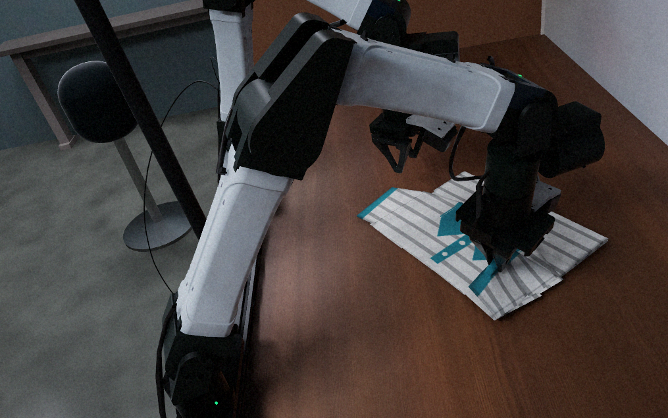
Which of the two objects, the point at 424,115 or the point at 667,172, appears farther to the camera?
the point at 667,172

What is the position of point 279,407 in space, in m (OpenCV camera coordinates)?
(-0.069, 0.249, 0.667)

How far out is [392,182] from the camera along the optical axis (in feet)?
3.327

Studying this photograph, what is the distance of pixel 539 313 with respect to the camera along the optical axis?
70.4 cm

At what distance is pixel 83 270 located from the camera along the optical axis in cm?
224.2

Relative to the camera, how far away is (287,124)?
43.1 centimetres

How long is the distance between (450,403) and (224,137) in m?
0.402

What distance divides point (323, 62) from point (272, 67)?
8.7cm

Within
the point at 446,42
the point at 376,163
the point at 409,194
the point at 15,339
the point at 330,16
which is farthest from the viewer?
the point at 15,339

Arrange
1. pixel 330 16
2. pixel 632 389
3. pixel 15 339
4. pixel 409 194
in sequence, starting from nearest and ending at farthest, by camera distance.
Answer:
pixel 632 389, pixel 409 194, pixel 330 16, pixel 15 339

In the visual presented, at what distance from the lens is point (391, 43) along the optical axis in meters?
0.770

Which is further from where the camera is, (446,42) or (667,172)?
(667,172)

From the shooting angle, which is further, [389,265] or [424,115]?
[389,265]

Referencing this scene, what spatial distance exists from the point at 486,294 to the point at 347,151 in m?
0.532

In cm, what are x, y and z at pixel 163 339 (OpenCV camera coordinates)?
(-18.0, 13.8, 56.0)

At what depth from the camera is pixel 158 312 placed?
194.5cm

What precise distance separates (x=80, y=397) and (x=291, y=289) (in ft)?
4.050

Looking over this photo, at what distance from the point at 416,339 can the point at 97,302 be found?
1702 millimetres

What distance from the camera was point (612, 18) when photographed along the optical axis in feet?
3.453

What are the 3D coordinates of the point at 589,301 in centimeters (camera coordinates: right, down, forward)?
(33.9, 12.3, 70.3)

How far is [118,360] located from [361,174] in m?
1.220

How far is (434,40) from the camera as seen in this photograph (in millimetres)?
778

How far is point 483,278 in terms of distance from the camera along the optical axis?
2.310 ft
